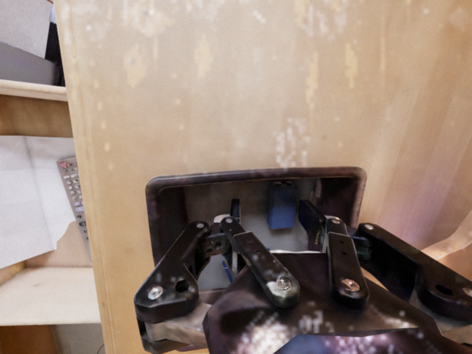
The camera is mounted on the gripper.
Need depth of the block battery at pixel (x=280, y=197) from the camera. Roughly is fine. 17 cm.
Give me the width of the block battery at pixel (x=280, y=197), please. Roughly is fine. 3 cm.
